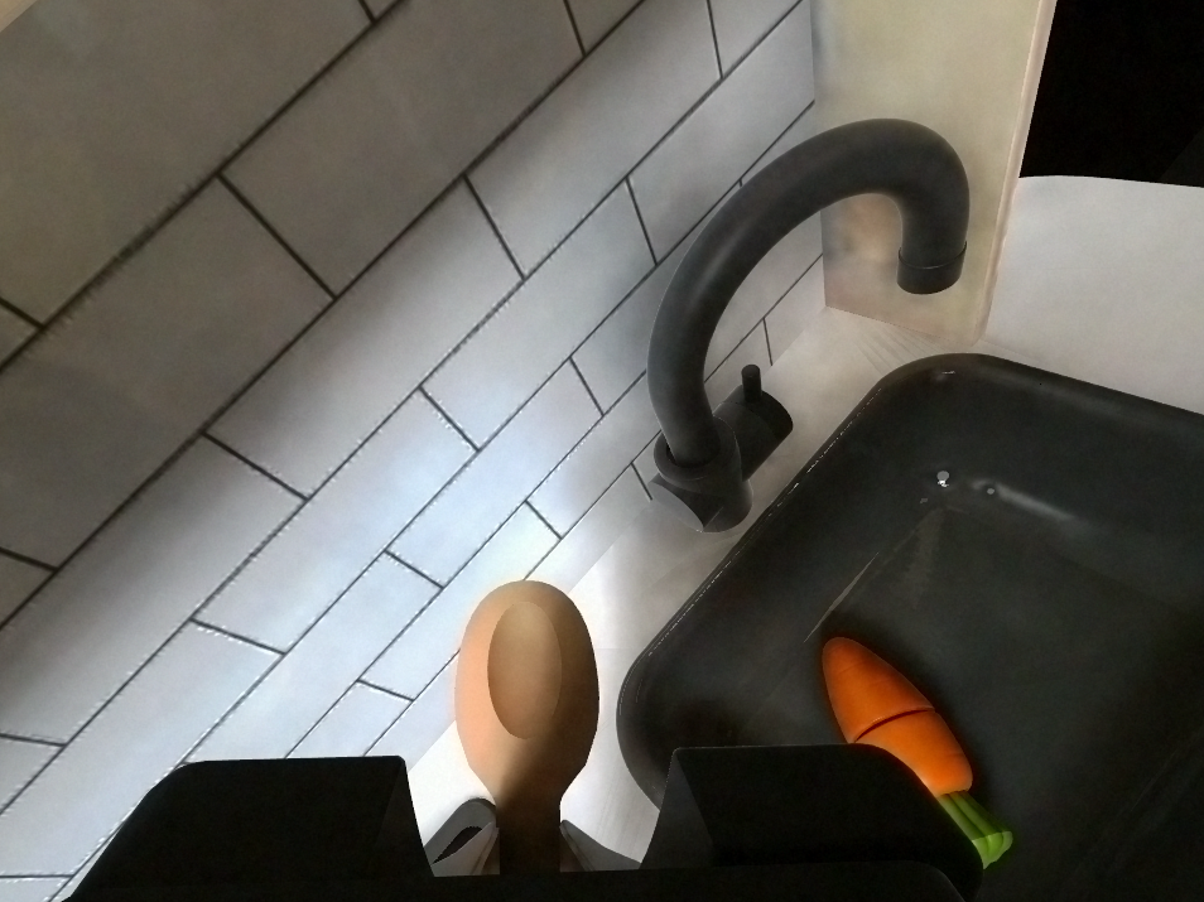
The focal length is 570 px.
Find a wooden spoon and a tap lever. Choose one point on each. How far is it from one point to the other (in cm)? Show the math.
Wooden spoon: pixel (530, 708), depth ≈ 14.3 cm
Tap lever: pixel (775, 416), depth ≈ 24.5 cm
Difference across the image ≈ 13.6 cm
Depth difference = 24.5 - 14.3 = 10.2 cm
Straight-line distance = √(difference across the image² + depth difference²) = √(13.6² + 10.2²) = 17.0 cm
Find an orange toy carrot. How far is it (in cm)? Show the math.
Location: (862, 690)
Opposite edges: (857, 642), (888, 721)
Apparent span = √((888 - 857)² + (721 - 642)²) = 85 px
Physical span ≈ 3.8 cm
Distance = focal length × physical span / apparent span = 570 × 3.8 / 85 = 25.5 cm
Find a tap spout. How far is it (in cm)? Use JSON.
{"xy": [785, 198], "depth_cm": 16.1}
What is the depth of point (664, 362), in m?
0.191
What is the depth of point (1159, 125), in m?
0.875
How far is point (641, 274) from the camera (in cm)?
21.3
